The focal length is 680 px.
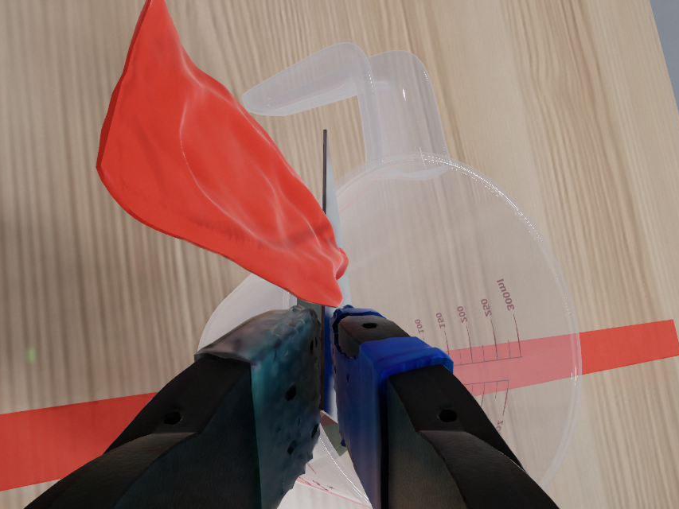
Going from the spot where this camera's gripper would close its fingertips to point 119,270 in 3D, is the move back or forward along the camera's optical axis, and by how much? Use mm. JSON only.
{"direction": "forward", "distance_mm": 93}

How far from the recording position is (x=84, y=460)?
7.77 inches

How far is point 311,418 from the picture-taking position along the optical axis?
0.108 meters

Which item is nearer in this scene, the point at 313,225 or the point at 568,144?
the point at 313,225

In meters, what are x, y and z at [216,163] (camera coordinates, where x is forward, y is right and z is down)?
(0.065, -0.012, -0.009)

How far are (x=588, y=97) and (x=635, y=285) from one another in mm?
109

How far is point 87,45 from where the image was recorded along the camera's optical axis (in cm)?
22.8

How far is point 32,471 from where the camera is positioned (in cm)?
19.0

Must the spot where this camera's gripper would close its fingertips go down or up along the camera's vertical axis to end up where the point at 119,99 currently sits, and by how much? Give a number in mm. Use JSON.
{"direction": "up", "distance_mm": 21}

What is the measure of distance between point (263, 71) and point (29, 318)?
125 millimetres

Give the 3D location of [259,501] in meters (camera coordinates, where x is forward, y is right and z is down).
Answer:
(0.098, -0.011, 0.036)

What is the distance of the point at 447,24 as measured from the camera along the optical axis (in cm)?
32.8

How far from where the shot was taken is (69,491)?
0.206 feet

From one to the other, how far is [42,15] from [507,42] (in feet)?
0.738

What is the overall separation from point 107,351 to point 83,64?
0.094 metres

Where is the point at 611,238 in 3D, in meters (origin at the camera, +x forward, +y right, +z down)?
(0.358, 0.145, -0.008)

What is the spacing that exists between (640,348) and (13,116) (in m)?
0.305

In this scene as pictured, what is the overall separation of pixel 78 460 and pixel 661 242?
1.068 ft

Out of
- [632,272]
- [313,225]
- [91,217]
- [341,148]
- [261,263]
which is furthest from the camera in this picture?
[632,272]

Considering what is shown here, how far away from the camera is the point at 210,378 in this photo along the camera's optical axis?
0.087 meters

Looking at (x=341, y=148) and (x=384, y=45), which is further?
(x=384, y=45)

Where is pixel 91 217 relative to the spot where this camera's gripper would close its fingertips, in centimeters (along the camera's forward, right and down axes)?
(9.2, -7.5, -2.1)

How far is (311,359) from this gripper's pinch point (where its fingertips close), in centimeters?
2.1

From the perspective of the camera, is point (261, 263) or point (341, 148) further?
point (341, 148)

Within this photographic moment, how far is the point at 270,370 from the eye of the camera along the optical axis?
9.2cm

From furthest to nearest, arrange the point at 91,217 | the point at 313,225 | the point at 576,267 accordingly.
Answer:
the point at 576,267, the point at 91,217, the point at 313,225

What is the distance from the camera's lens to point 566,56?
376mm
